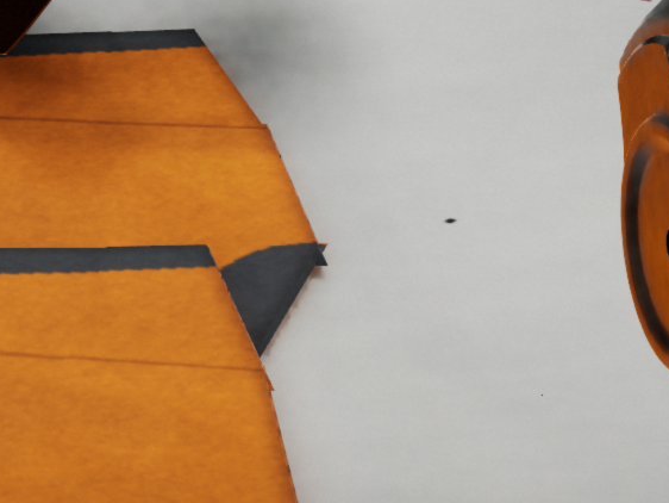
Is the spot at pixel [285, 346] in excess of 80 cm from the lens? yep
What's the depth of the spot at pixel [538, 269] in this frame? about 116.8 cm
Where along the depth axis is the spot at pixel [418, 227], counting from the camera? about 118.9 cm
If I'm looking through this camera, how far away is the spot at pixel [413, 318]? about 114.2 cm
